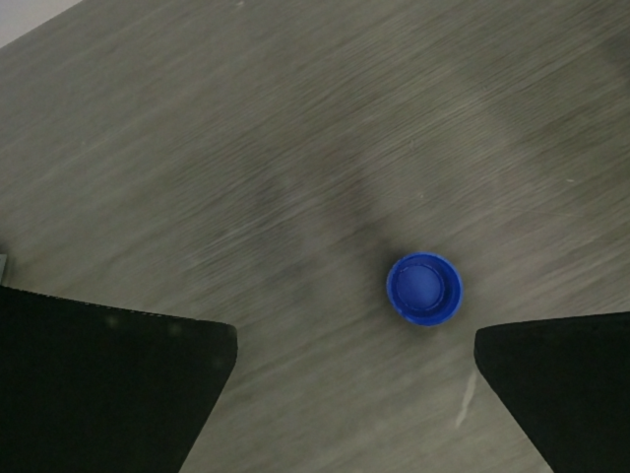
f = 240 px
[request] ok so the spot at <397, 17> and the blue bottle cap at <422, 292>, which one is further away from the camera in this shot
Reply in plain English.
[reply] It would be the spot at <397, 17>.
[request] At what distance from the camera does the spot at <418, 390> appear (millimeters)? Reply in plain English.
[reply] Looks like 105 mm.
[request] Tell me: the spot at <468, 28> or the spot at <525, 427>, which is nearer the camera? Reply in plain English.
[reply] The nearer one is the spot at <525, 427>.
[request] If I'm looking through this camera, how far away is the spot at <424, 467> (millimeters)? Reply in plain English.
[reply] 100 mm from the camera.
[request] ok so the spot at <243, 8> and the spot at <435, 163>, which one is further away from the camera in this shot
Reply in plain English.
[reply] The spot at <243, 8>, it's more distant.
